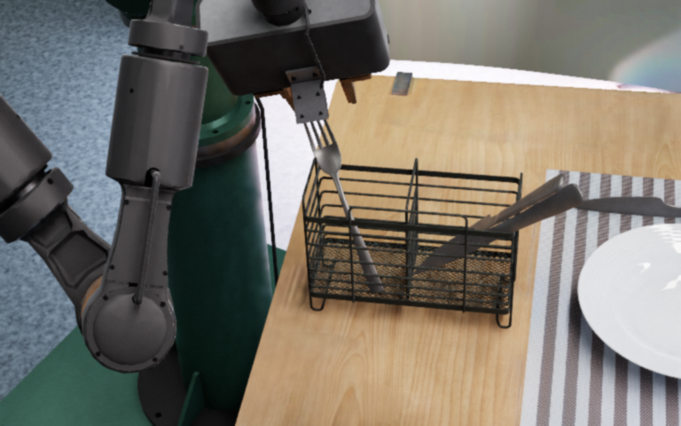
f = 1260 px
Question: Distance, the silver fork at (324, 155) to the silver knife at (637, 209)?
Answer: 0.35 m

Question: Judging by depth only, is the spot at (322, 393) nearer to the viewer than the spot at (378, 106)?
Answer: yes

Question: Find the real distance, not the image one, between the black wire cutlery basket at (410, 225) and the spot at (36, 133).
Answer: 1.56 m

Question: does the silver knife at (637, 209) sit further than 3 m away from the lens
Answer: no

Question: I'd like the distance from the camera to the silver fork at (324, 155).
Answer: 1.22 m

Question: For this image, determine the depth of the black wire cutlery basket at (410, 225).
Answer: 1.15 m

